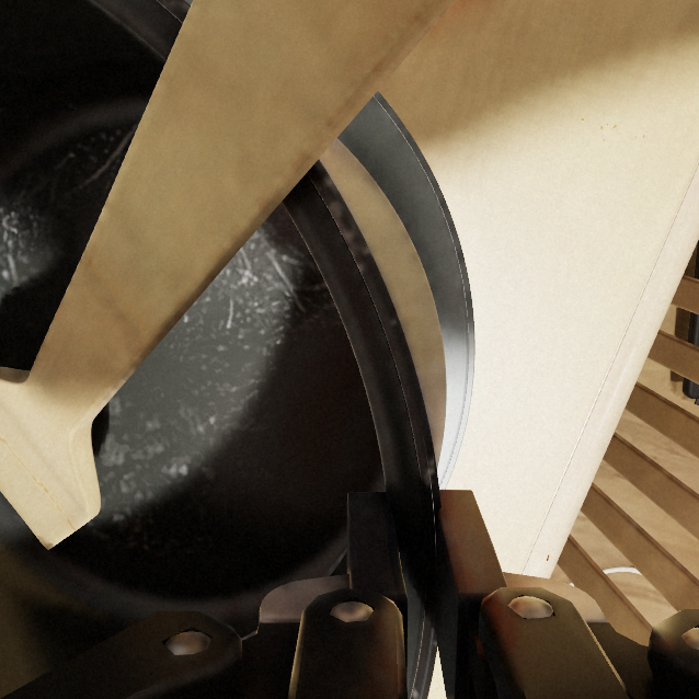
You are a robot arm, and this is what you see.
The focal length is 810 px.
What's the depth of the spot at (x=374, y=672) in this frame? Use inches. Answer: The camera sees the spot at (x=374, y=672) at a depth of 3.2 inches.
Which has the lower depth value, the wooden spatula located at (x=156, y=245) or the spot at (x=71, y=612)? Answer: Measured from the camera, the closer of the wooden spatula located at (x=156, y=245) and the spot at (x=71, y=612) is the wooden spatula located at (x=156, y=245).
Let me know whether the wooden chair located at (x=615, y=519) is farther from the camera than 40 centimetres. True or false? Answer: true
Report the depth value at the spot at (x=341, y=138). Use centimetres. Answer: The camera is separated from the spot at (x=341, y=138) by 25.6 centimetres.
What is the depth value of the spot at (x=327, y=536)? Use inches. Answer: The spot at (x=327, y=536) is at a depth of 11.3 inches.
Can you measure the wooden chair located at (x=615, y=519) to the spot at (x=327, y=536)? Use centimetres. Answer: From the wooden chair located at (x=615, y=519) to the spot at (x=327, y=536) it is 39.8 centimetres.
